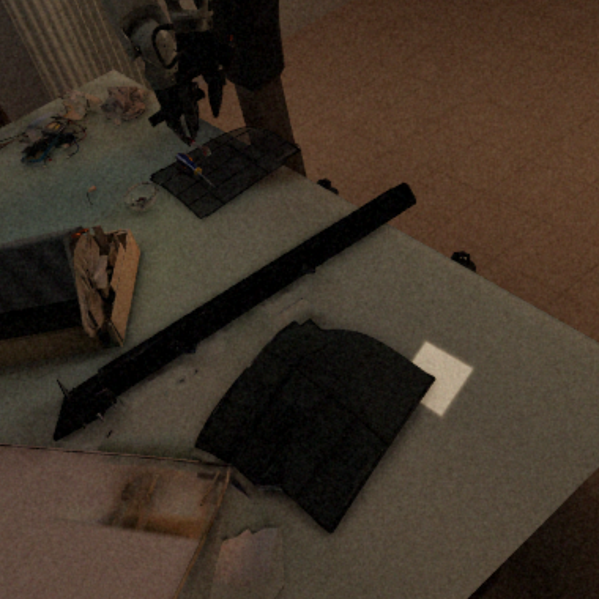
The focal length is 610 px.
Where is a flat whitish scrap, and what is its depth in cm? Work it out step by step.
Pixel: (252, 591)
Opposite edges: (216, 567), (283, 582)
Size in pixels = √((283 - 216)² + (582 - 567)²) = 69 px
True size ≈ 9.7 cm
Distance from the camera = focal length × true size / size in pixels = 610 × 9.7 / 69 = 85.8 cm
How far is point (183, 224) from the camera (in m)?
1.405
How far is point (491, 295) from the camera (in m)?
1.055
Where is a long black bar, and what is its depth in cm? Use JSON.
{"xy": [115, 372], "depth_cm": 109.9}
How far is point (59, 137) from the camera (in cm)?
181.4
